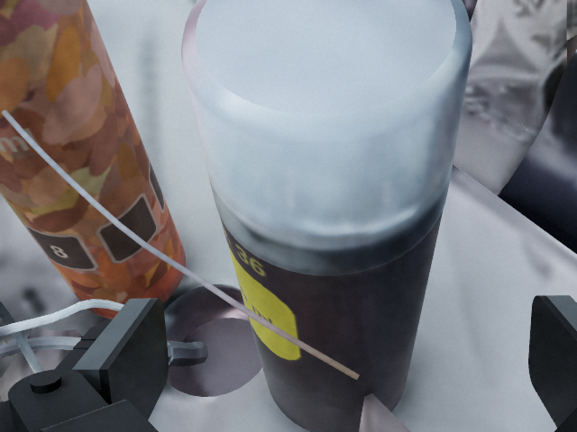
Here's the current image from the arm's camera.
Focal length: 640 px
Compare the depth of the point at (472, 205) and the point at (266, 12); which is closer to the camera? Answer in a sentence.
Pretty sure it's the point at (266, 12).
Between the point at (167, 1) and the point at (341, 100), what's the distance? Measure in inches. Tell me briefly.
About 15.1 inches, straight-line.
Do you think the point at (145, 36) or the point at (107, 88) is closer to the camera? Answer in a sentence.
Pretty sure it's the point at (107, 88).
Which one is farther, camera-wise: the point at (341, 100) or the point at (167, 1)? Answer in a sentence.
I'd go with the point at (167, 1).
Please tell me the depth of the point at (151, 319) as seen from the camera. Measure in inches. Answer in a sentence.
The depth is 5.5 inches.
How much distance lies between the point at (107, 88) and the point at (145, 36), point to point? Measure in inches. Tell me briefly.
roughly 9.4 inches
